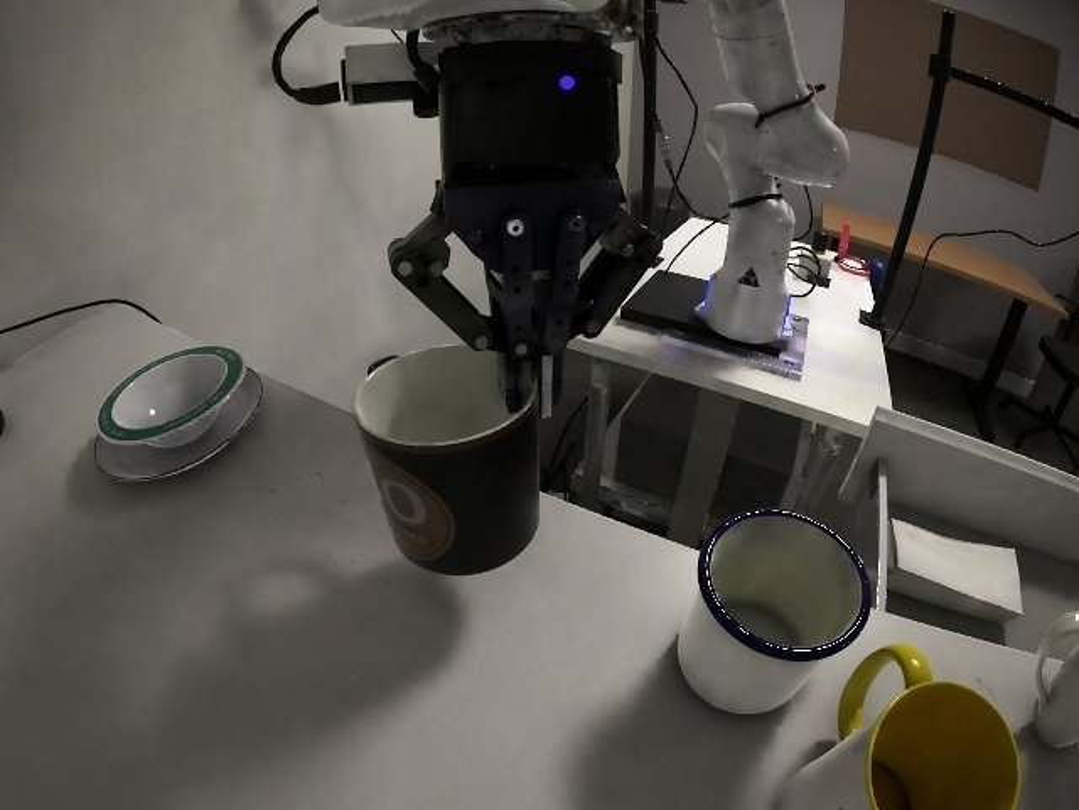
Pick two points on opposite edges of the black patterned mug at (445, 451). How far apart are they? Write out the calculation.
Physical span ≈ 12.4 cm
Opposite edges: (445, 344), (445, 575)
Span in pixels = 575 - 344 = 231 px
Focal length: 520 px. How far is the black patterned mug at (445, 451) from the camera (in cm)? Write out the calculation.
Distance from the camera = focal length · physical span / span in pixels = 520 · 12.4 / 231 = 27.9 cm
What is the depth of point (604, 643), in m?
0.28
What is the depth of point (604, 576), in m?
0.32
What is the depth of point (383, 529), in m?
0.35
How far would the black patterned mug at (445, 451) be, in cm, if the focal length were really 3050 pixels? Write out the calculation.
Distance from the camera = focal length · physical span / span in pixels = 3050 · 12.4 / 231 = 163.7 cm
